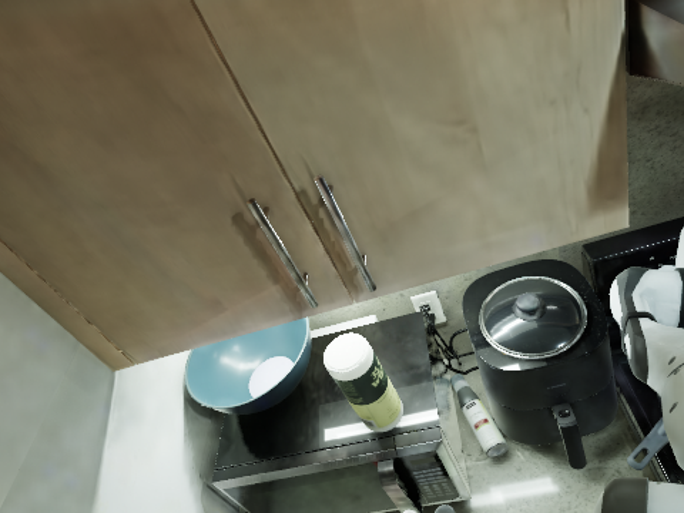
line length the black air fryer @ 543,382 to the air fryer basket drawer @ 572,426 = 4.0 inches
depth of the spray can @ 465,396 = 47.4 inches
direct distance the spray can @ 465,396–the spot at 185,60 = 38.3 inches
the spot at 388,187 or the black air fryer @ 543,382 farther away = the black air fryer @ 543,382
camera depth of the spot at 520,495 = 41.6 inches
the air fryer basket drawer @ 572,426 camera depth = 37.9 inches
